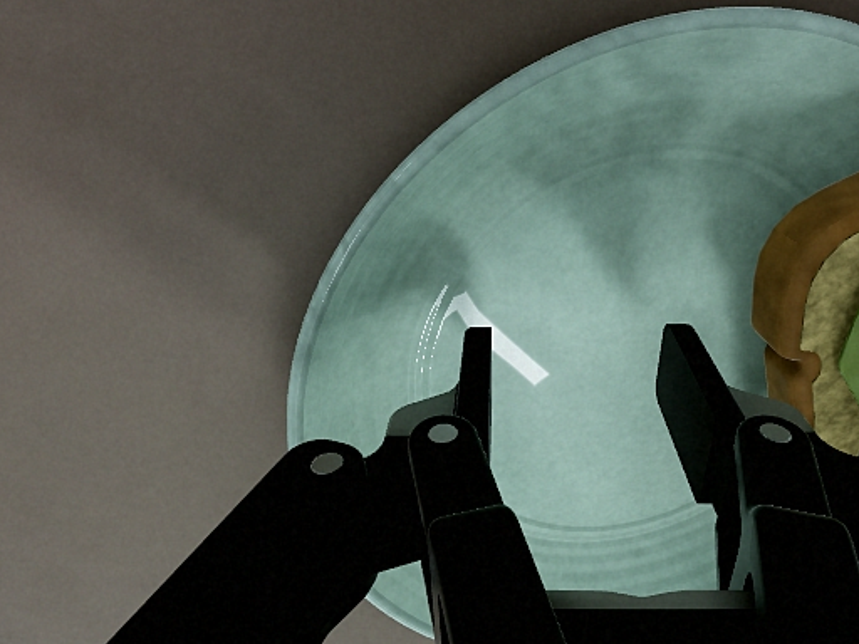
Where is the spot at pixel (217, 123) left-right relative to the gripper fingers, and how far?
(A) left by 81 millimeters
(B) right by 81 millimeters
(A) left by 81 millimeters
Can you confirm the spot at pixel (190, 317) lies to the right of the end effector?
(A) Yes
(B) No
(B) No
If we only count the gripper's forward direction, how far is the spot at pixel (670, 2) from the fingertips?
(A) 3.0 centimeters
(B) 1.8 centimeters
(A) 3.0 centimeters
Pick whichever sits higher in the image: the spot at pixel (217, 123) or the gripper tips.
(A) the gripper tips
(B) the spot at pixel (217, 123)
(B) the spot at pixel (217, 123)
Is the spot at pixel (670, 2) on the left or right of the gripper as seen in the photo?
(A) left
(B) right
(B) right
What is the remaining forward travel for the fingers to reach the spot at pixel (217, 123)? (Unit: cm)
1.0 centimeters
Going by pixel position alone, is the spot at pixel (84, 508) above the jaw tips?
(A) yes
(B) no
(B) no
